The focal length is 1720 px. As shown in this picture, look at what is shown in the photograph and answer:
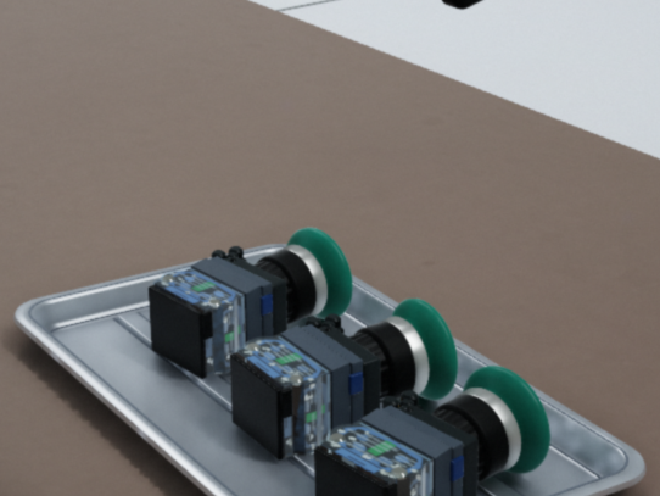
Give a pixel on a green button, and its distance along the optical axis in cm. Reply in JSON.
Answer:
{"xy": [298, 288], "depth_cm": 69.3}

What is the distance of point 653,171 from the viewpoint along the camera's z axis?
90.7 cm

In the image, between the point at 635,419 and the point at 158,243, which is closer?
the point at 635,419

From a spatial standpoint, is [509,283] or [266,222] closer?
[509,283]

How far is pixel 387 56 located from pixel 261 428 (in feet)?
1.65

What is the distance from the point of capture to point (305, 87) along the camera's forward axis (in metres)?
1.02

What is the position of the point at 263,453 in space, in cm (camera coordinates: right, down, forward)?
(-2.4, 7.4, 62.0)

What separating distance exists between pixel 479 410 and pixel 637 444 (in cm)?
8.4

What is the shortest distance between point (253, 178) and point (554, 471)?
31.1cm

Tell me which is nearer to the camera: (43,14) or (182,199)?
(182,199)

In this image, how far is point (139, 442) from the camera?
2.060 feet

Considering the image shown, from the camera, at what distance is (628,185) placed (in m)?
0.89

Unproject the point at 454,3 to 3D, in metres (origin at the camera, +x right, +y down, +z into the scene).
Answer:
(0.032, -0.062, 0.440)

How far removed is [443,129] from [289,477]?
0.39m

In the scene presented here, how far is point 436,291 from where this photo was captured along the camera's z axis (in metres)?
0.76

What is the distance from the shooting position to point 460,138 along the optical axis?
946 millimetres

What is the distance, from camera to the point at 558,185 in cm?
88.3

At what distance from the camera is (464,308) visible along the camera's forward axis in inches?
29.26
